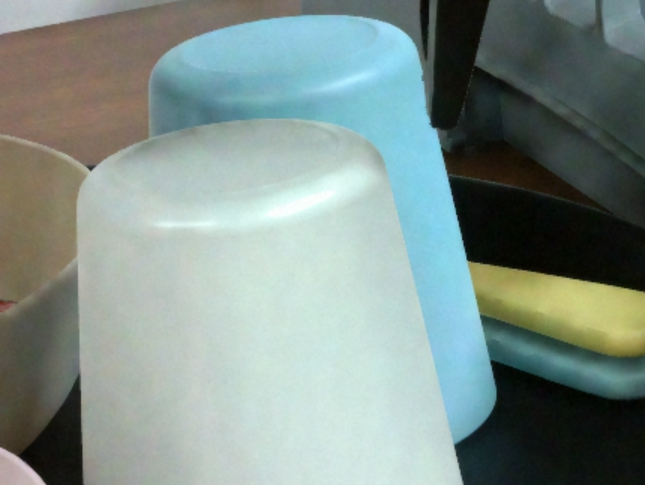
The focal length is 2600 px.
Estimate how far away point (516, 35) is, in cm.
69.1
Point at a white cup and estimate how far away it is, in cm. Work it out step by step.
Location: (212, 434)
Edges: (81, 385), (437, 375)
Size in the image = sqrt((437 - 81)^2 + (385 - 375)^2) = 356 px
True size ≈ 6.6 cm
Distance from the camera = focal length * true size / size in the image = 2600 * 6.6 / 356 = 48.2 cm
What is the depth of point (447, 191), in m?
0.558
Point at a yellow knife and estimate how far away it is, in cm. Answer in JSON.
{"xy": [594, 328], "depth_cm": 57.4}
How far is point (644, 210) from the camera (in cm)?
67.1
